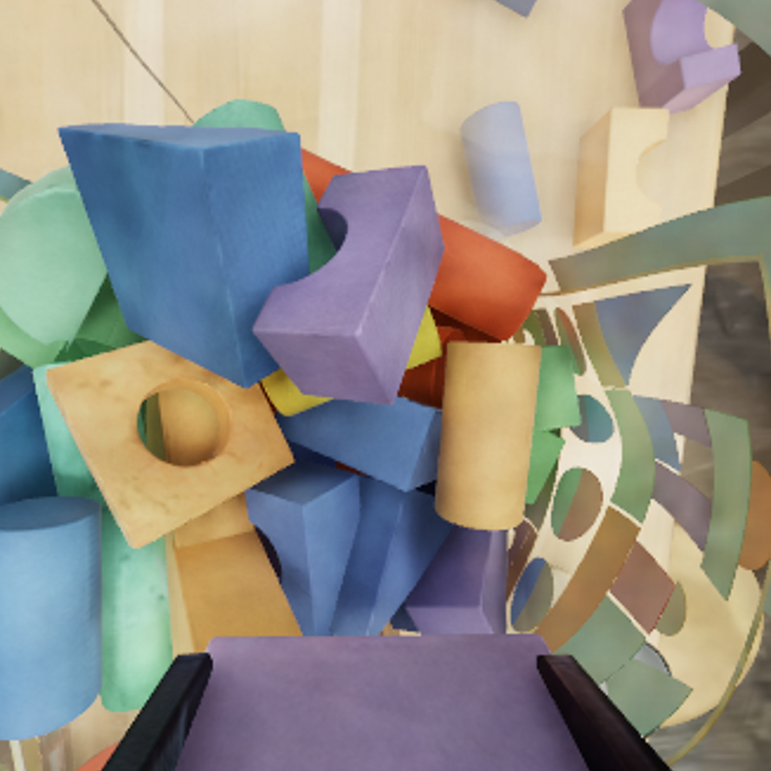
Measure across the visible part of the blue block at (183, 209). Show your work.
True span ~ 7.5 cm
Opposite edges: (183, 125), (183, 357)
Span in pixels = 357 - 125 = 232 px
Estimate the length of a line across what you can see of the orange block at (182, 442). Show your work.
True span ~ 7.3 cm
Opposite edges: (133, 345), (215, 508)
Span in pixels = sqrt((215 - 133)**2 + (508 - 345)**2) = 182 px
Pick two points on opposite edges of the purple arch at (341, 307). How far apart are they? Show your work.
True span ~ 8.5 cm
Opposite edges: (313, 394), (389, 167)
Span in pixels = sqrt((389 - 313)**2 + (394 - 167)**2) = 239 px
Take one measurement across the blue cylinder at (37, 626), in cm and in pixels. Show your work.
True span ~ 8.2 cm
Opposite edges: (37, 499), (37, 737)
Span in pixels = 737 - 499 = 238 px
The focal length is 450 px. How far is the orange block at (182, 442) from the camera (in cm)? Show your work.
Depth = focal length * true span / span in pixels = 450 * 7.3 / 182 = 18.0 cm
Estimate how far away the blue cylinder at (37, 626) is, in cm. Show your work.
Depth = focal length * true span / span in pixels = 450 * 8.2 / 238 = 15.5 cm
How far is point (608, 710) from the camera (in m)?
0.072
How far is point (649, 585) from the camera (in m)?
0.162
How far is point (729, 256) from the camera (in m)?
0.108
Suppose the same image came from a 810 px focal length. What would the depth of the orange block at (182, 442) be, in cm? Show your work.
Depth = focal length * true span / span in pixels = 810 * 7.3 / 182 = 32.5 cm
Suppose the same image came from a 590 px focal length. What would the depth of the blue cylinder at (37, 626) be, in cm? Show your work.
Depth = focal length * true span / span in pixels = 590 * 8.2 / 238 = 20.3 cm
